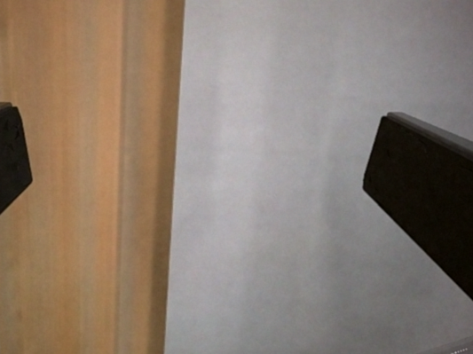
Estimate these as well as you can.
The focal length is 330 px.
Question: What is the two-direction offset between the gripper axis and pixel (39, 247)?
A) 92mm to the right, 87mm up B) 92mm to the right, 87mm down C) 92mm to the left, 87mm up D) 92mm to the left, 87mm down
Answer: D) 92mm to the left, 87mm down

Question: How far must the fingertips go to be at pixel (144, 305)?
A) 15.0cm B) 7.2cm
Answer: A) 15.0cm

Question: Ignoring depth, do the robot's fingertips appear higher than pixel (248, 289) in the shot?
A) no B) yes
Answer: B) yes

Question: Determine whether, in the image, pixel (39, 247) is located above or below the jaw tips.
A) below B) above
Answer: A) below

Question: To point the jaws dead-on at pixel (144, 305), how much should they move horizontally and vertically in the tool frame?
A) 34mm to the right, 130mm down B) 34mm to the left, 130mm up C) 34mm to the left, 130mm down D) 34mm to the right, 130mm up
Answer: C) 34mm to the left, 130mm down

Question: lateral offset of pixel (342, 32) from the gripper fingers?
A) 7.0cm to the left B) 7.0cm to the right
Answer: B) 7.0cm to the right

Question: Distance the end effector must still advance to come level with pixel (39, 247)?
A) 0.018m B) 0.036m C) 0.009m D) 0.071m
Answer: D) 0.071m

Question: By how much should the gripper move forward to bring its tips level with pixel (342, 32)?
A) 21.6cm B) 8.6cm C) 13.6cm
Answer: B) 8.6cm

